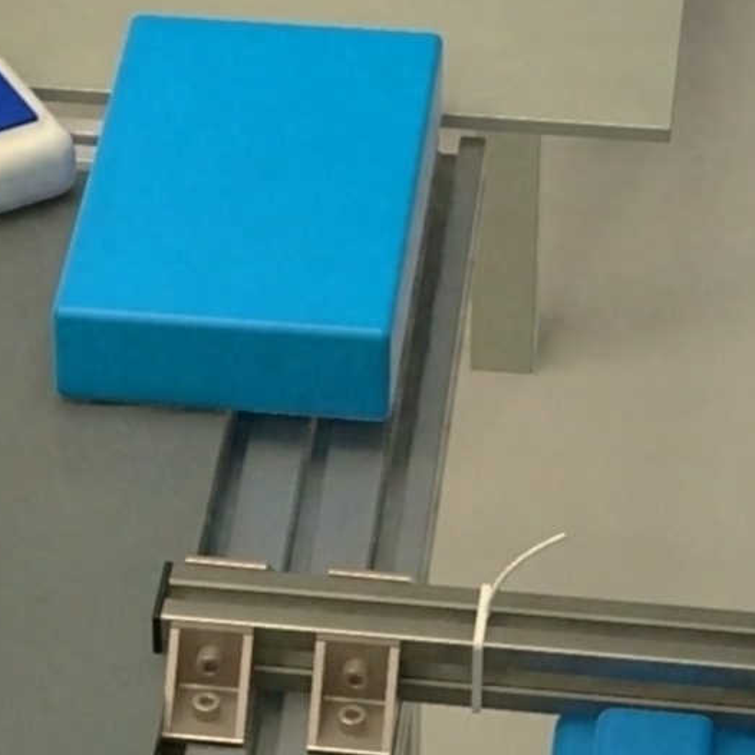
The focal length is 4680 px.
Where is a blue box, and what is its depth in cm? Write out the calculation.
Pixel: (326, 175)
Opposite edges: (82, 201), (421, 227)
Span in the image = √((421 - 82)² + (227 - 201)²) = 340 px
Real span ≈ 12.7 cm
Depth = focal length · real span / span in the image = 4680 · 12.7 / 340 = 174.8 cm
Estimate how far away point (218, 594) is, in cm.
161.7
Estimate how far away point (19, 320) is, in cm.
176.2
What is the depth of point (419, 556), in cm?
166.6
